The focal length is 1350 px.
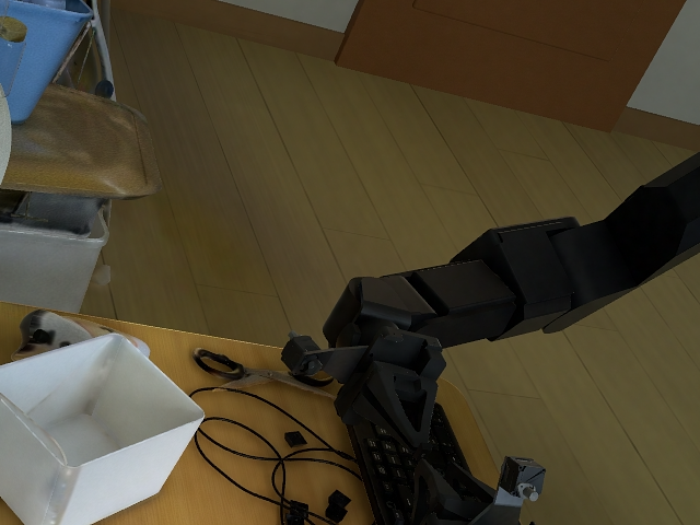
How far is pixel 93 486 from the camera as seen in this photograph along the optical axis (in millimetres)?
1087

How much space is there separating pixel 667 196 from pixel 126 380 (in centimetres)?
59.8

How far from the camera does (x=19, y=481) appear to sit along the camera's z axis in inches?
42.93

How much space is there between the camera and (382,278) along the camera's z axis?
1.34 m

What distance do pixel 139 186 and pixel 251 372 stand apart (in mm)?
605

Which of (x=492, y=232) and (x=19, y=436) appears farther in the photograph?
(x=492, y=232)

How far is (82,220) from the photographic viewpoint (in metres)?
1.96

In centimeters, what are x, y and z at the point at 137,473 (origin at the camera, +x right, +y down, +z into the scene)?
(-17.9, 17.7, 113.1)

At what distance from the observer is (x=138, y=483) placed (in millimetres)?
1147

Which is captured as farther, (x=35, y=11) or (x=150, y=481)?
(x=35, y=11)

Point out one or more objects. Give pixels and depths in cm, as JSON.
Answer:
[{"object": "scissors", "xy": [300, 380], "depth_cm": 141.1}, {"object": "black cable", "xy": [349, 458], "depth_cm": 132.9}]

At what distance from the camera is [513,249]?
1431 millimetres

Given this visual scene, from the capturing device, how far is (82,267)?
2.00 m

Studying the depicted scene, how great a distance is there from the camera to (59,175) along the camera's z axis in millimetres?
1865

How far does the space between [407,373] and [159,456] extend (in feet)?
0.78

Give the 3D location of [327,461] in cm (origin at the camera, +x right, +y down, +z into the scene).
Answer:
(-2.2, 19.5, 132.4)

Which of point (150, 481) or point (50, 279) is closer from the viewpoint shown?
point (150, 481)

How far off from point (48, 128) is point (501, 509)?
1.17 m
